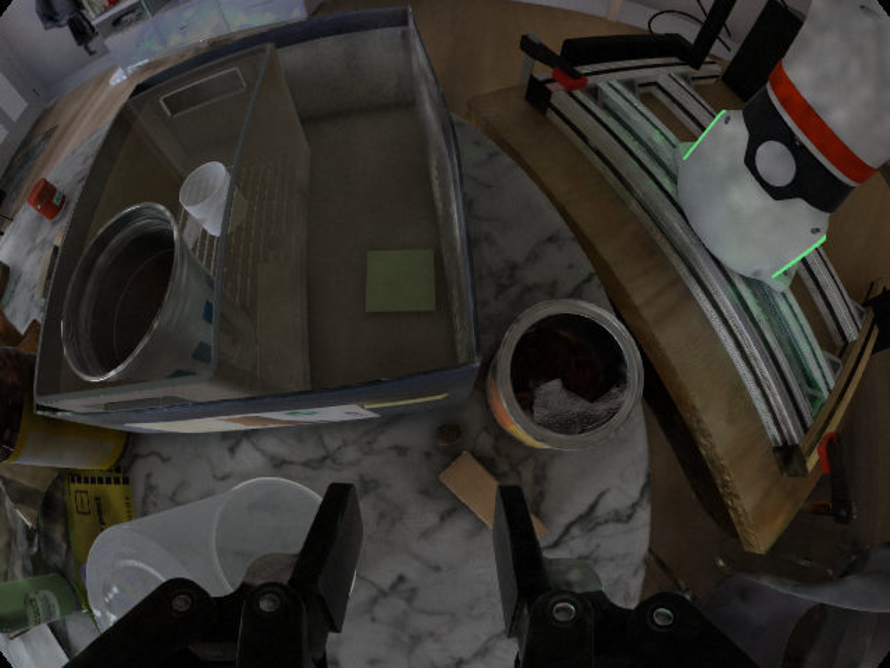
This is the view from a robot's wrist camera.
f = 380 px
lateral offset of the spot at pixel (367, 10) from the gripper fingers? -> left by 5.8 centimetres
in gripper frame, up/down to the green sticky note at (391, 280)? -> up by 3.7 centimetres
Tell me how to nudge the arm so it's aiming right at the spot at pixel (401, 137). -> left by 3.6 centimetres; up by 16.4 centimetres
